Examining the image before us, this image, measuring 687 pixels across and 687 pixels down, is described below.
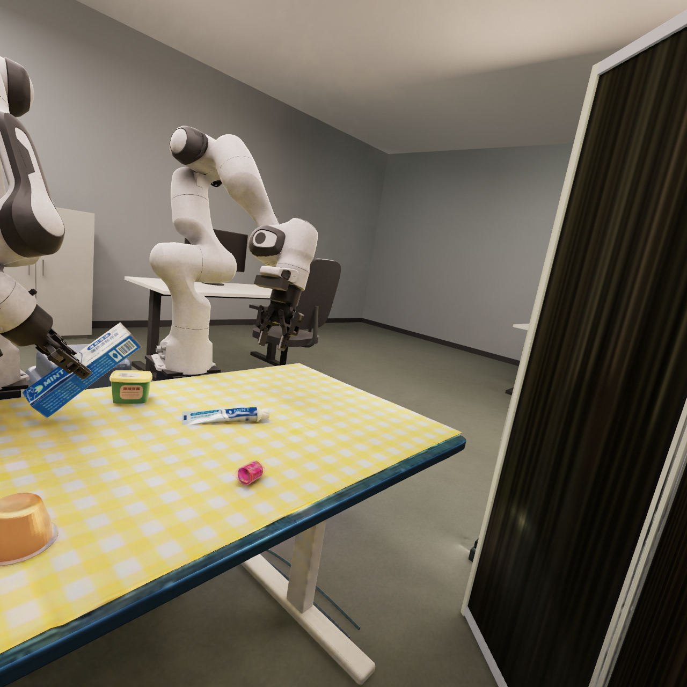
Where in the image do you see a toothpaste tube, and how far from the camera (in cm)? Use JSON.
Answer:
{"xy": [210, 416], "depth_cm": 96.1}

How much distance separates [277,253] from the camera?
106.3 centimetres

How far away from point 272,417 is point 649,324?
86.6 centimetres

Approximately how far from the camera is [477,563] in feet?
4.58

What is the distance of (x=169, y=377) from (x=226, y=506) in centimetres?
69.4

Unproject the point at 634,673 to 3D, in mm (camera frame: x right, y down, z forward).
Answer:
(453, 513, 641)

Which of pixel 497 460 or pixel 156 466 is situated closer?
pixel 156 466

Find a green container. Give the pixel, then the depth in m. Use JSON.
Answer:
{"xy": [127, 391], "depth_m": 0.983}

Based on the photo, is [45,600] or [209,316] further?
[209,316]

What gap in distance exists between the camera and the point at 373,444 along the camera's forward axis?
3.215 ft

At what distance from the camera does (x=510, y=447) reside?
4.245ft

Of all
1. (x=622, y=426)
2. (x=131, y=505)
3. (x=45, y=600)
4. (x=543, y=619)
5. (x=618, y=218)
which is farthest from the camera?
(x=543, y=619)

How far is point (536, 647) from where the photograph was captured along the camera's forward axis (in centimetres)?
107.1

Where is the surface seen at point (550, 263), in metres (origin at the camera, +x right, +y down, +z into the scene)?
(0.600, -0.232, 1.193)

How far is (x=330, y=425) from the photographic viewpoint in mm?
1050

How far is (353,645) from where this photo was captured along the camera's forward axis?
123.4 centimetres

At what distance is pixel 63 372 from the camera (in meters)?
0.83

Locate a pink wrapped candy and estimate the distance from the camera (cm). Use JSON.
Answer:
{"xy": [247, 474], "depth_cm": 72.7}

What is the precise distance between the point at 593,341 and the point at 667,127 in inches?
18.73

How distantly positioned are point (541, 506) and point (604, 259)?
665 millimetres
